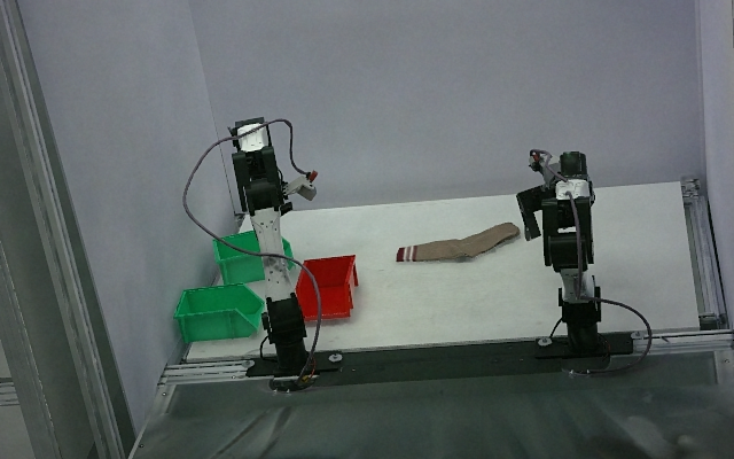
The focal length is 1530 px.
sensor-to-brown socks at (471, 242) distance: 3.61 m
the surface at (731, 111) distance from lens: 2.76 m
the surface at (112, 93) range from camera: 3.14 m
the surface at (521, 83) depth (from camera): 3.74 m
